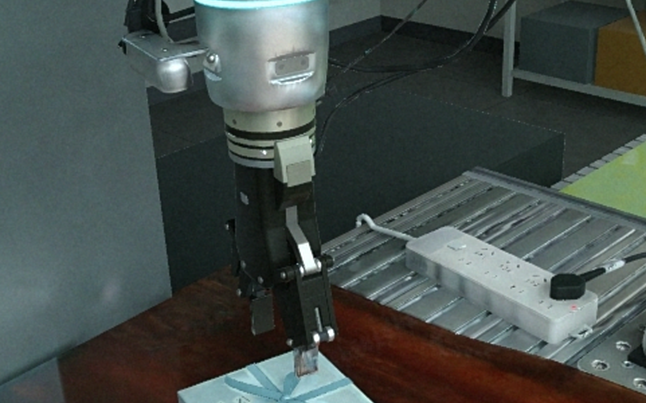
Give the depth of the spot at 536,306 relative to the camera. (Unit: m) Leave out the unit.
Answer: 1.044
Answer this for the image: the white power strip seen at 492,273 closer to the camera than the spot at 558,195? Write 1 for yes and 0 for no.
Answer: 1
Which has the larger depth value, the spot at 316,355 or the spot at 445,136?
Answer: spot at 445,136
The spot at 645,278 is how far from the camera in m? Leave out the unit.
Answer: 1.151
the depth at the spot at 44,129 in m? Leave out the unit.
Answer: 0.962
Estimate the camera's range to the spot at 466,160. (Unit: m) Leave out the unit.
Answer: 1.647
Between the white power strip seen at 492,273 and the spot at 44,129, what's the distance in m? Leave out the unit.
Answer: 0.519
